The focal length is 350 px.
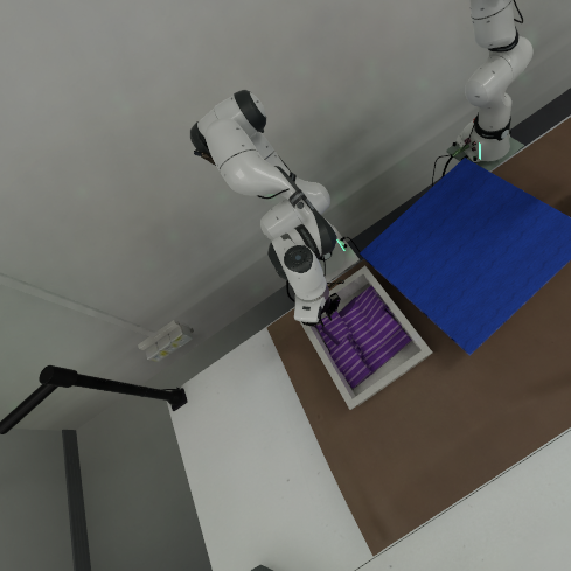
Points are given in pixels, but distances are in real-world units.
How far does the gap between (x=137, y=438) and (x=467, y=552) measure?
6.826ft

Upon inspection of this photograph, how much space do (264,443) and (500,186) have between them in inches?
44.77

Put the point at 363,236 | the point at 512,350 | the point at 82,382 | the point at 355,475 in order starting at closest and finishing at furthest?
the point at 512,350
the point at 355,475
the point at 82,382
the point at 363,236

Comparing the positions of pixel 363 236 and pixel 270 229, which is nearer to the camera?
pixel 270 229

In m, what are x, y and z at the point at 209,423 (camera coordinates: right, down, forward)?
(-0.251, 0.491, 1.284)

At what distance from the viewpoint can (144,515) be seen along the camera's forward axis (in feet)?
6.896

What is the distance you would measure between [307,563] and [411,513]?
0.326 metres

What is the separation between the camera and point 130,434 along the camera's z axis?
7.820ft

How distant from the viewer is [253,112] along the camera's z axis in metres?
0.937

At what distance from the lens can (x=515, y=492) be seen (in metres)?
0.788

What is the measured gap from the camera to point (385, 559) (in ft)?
2.848

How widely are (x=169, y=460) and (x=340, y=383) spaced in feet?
5.200

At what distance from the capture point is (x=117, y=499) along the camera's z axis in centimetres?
222.9

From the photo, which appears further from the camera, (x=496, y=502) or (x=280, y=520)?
(x=280, y=520)

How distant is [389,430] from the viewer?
98.9 cm

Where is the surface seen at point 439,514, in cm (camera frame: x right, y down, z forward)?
(41.1, 60.7, 84.9)

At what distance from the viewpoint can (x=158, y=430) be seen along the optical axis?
2.301m

